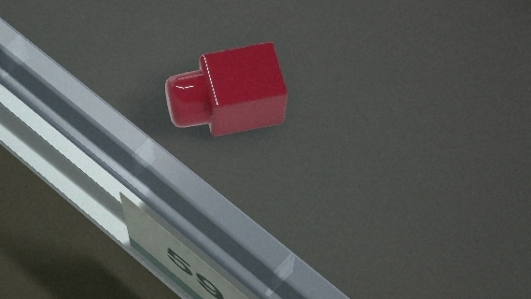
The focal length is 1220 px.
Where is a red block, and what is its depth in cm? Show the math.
Pixel: (223, 96)
Edge pixels: (167, 103), (283, 81)
Apparent size = sqrt((283 - 167)^2 + (103 - 81)^2) = 118 px
Actual size ≈ 5.9 cm
Distance = focal length * actual size / apparent size = 1220 * 5.9 / 118 = 61.0 cm
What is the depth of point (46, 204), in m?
0.616
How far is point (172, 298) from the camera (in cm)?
59.2
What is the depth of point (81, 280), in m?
0.597
